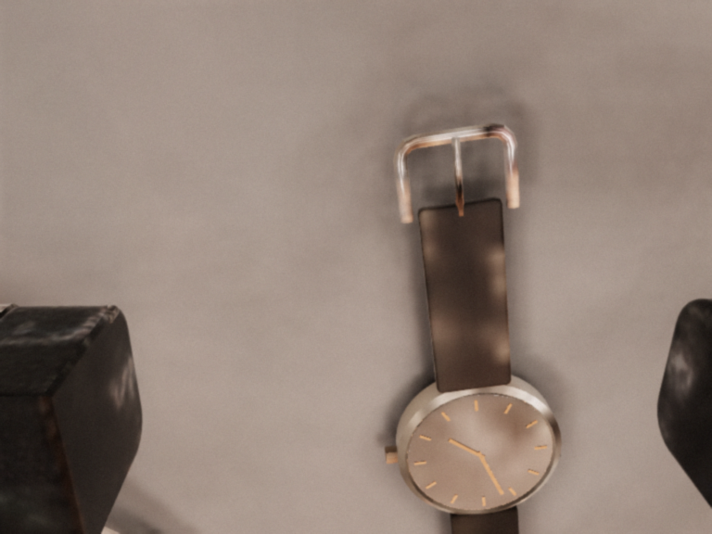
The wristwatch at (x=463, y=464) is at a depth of 0.130 m.
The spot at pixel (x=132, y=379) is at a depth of 0.061 m.
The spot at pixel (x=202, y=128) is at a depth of 0.109 m.
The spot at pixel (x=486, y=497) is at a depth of 0.133 m.
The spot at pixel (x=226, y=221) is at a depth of 0.116 m.
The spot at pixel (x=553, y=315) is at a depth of 0.125 m.
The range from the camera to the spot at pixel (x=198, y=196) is 0.114 m.
